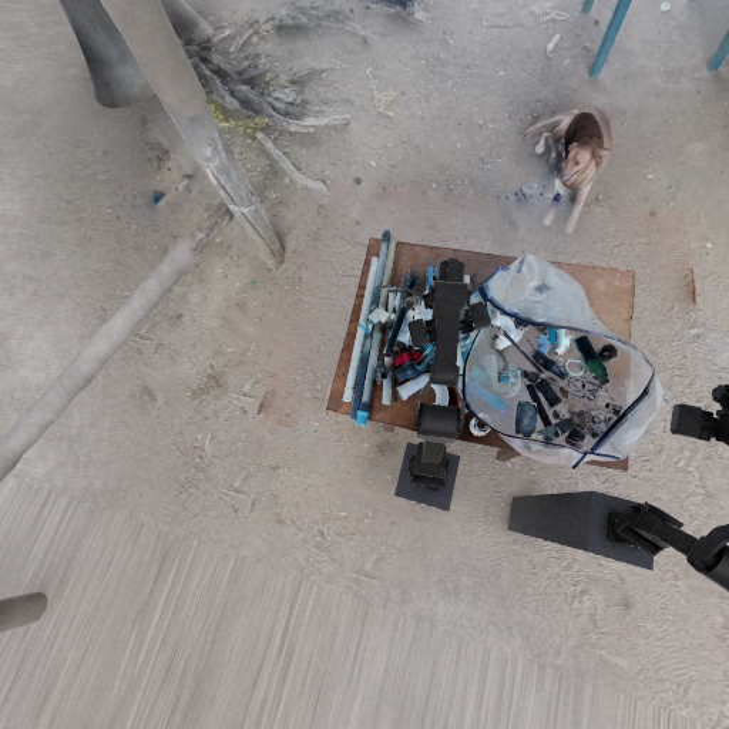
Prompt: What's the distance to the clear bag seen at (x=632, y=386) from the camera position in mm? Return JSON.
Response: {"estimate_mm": 1015}

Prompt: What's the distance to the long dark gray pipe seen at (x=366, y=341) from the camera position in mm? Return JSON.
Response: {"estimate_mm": 1153}

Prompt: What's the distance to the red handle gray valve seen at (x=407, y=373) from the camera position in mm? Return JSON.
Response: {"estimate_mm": 1086}

